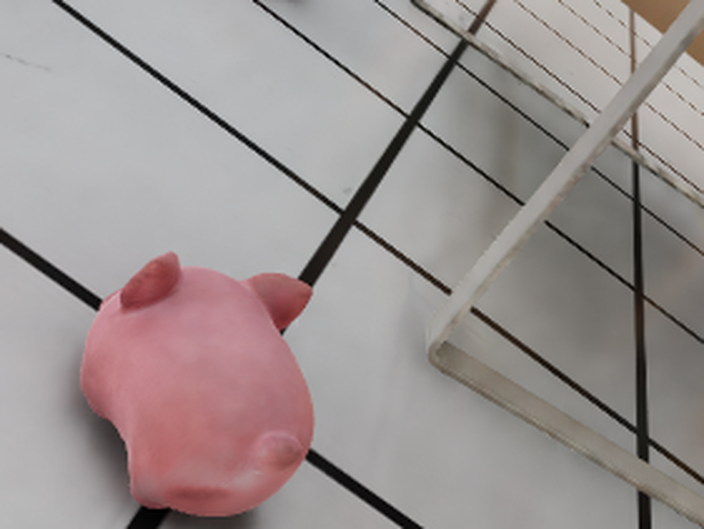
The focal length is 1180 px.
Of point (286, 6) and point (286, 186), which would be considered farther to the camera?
point (286, 6)

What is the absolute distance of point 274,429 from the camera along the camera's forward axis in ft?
0.590

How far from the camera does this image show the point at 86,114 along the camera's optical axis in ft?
0.891

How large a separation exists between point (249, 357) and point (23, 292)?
0.162 ft

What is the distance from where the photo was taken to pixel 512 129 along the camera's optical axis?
46.7 cm

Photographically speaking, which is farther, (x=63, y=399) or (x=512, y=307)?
(x=512, y=307)

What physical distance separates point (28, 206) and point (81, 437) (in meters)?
0.058

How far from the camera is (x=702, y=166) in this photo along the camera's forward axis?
0.639 m

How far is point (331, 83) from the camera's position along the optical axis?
382 mm

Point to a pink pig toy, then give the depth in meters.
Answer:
(174, 357), 0.183 meters

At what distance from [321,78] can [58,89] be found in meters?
0.122

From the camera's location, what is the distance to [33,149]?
0.812 feet

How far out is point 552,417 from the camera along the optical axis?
28.8 cm

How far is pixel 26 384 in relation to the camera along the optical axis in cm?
19.4

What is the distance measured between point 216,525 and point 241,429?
0.081ft

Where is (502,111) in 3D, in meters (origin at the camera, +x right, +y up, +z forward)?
(0.062, 0.063, 0.478)

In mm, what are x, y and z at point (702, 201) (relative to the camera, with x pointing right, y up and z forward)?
(172, 31, 563)

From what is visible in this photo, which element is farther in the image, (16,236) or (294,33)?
(294,33)
